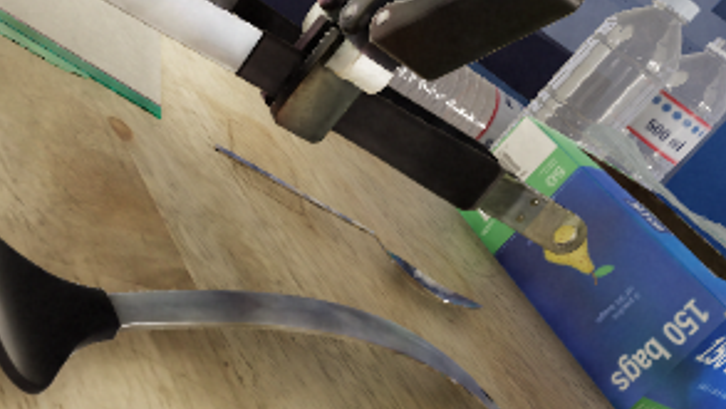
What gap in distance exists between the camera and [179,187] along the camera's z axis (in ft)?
1.231

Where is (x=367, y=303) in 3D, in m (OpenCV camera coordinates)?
(0.001, 0.042, 0.412)

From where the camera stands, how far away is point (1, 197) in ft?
0.911

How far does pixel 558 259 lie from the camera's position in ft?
1.911

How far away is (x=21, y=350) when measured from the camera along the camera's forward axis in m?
0.214

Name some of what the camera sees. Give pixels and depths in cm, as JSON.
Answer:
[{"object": "slotted spatula", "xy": [43, 335], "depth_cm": 22.9}, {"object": "blue box", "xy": [670, 382], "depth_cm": 51.8}]

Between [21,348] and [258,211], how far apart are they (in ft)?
0.662

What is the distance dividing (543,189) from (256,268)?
29.1 centimetres

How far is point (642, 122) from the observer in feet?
2.602

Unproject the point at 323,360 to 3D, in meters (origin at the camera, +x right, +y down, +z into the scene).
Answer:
(-0.014, 0.055, 0.339)

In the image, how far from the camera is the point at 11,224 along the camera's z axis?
270 millimetres

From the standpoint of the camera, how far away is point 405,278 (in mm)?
460

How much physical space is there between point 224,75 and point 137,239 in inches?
9.76

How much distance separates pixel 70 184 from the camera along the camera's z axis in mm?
314

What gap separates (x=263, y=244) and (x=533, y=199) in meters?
0.111
